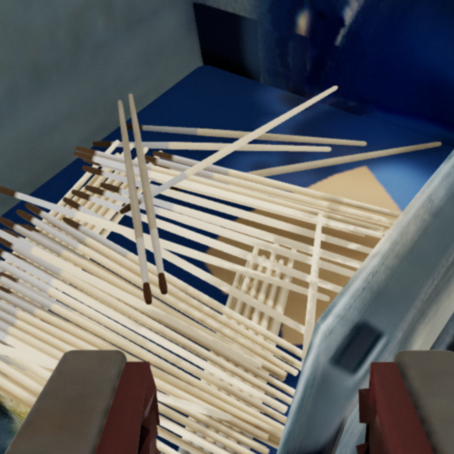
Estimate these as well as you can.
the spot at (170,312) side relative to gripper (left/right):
left
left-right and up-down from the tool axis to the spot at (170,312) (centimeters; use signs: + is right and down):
(-4, 11)
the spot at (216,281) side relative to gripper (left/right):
left
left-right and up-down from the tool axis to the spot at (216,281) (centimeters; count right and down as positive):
(-2, 10)
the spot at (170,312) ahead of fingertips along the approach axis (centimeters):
35
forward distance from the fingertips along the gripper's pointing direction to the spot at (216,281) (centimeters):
38
